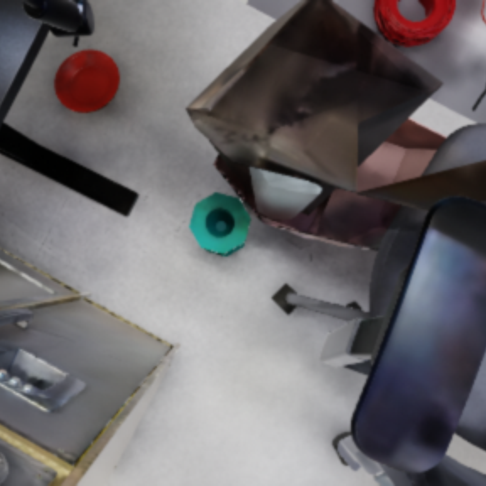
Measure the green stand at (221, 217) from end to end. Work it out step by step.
Physical size ≈ 12.9 cm
Edge pixels: (212, 252), (227, 195)
Apparent size = sqrt((227 - 212)^2 + (252 - 195)^2) = 59 px
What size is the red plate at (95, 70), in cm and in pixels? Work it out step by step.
Physical size ≈ 17.6 cm
Edge pixels: (64, 104), (111, 57)
Apparent size = sqrt((111 - 64)^2 + (104 - 57)^2) = 66 px
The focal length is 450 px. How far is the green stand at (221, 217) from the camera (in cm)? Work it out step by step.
Depth = focal length * physical size / apparent size = 450 * 12.9 / 59 = 98.4 cm
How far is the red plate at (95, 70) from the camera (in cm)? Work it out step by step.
Depth = focal length * physical size / apparent size = 450 * 17.6 / 66 = 120.0 cm
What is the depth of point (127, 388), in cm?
70.6
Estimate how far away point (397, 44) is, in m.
1.198
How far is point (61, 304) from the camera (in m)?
0.982
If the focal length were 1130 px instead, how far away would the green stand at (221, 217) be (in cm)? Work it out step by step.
Depth = focal length * physical size / apparent size = 1130 * 12.9 / 59 = 247.1 cm
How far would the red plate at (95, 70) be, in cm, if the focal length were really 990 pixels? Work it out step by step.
Depth = focal length * physical size / apparent size = 990 * 17.6 / 66 = 264.0 cm
